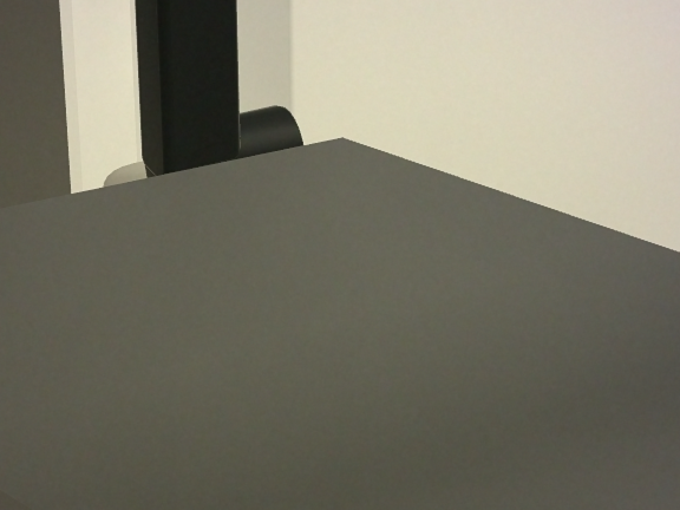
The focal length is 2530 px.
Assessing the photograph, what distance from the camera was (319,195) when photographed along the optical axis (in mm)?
522

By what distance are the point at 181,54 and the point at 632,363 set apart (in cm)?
56.2

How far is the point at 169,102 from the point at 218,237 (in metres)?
0.495

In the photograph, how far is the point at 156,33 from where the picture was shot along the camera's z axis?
986 millimetres

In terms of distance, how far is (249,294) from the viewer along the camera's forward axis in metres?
0.484

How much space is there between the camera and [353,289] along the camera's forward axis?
0.482 metres

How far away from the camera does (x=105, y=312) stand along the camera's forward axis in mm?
483

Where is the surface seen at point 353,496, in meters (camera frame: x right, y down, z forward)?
(0.002, 0.040, 0.415)

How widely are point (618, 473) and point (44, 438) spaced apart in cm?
10.1

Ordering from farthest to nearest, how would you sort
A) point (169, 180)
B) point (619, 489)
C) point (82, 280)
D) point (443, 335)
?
point (169, 180) → point (82, 280) → point (443, 335) → point (619, 489)

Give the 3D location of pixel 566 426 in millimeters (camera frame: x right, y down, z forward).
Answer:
(38, 29, 430)

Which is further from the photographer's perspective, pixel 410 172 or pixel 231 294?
pixel 410 172

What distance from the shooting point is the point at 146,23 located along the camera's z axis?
99.3cm

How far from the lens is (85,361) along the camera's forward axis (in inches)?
18.34

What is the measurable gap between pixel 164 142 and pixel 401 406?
1.894ft

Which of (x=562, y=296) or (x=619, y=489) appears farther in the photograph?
(x=562, y=296)

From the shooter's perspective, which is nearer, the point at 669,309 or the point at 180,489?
the point at 180,489

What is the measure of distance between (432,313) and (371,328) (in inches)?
0.49

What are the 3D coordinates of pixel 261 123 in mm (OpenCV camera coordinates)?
(-32, -54, 1033)

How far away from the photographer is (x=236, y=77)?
3.304 feet

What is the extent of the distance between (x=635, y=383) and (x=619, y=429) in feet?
0.053

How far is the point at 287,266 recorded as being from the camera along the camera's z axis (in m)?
0.494

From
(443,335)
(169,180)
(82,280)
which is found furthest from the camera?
(169,180)
